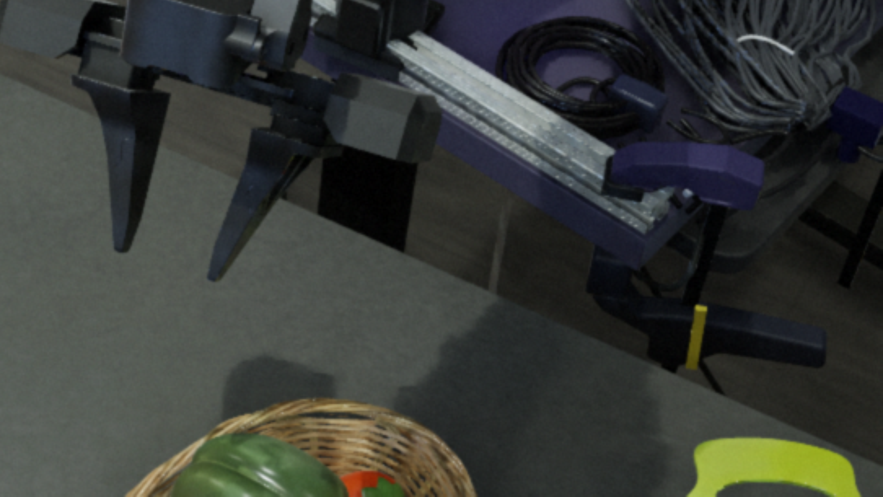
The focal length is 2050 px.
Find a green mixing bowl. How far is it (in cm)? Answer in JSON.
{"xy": [761, 457], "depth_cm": 102.7}
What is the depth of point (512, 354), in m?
1.166
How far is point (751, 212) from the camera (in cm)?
126.4
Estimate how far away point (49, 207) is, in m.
1.209
